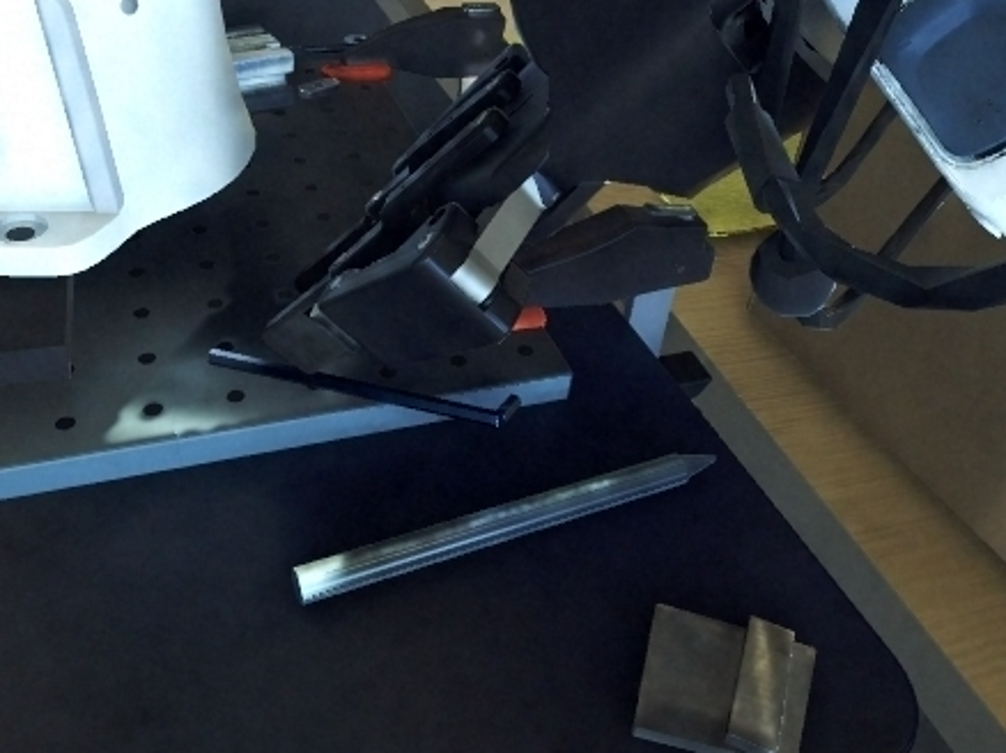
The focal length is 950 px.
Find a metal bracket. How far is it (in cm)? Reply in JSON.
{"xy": [683, 699], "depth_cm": 24.1}
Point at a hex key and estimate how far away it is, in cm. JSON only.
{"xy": [393, 396], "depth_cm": 30.6}
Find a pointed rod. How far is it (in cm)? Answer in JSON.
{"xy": [577, 503], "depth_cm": 28.7}
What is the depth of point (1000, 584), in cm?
36.8
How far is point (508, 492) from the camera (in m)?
0.30
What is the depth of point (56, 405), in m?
0.29
